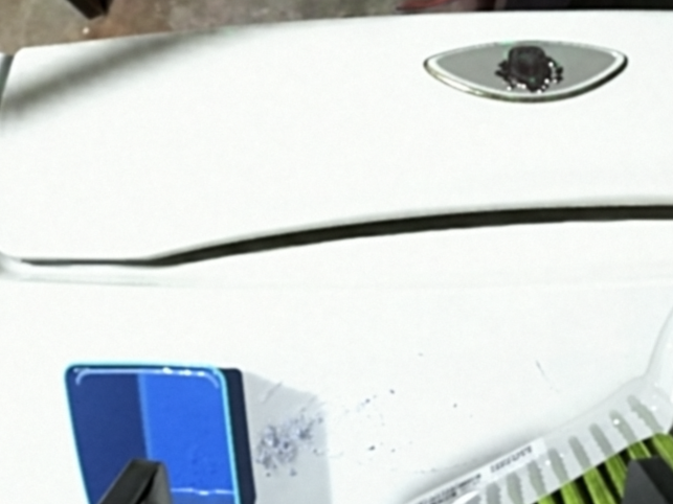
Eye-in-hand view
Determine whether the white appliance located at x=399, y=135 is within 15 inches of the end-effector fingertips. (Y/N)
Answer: Y
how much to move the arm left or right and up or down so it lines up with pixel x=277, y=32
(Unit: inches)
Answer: I'd say 2.2 inches to the left and 4.5 inches up.
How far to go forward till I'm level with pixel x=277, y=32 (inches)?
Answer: About 8.3 inches, forward only.
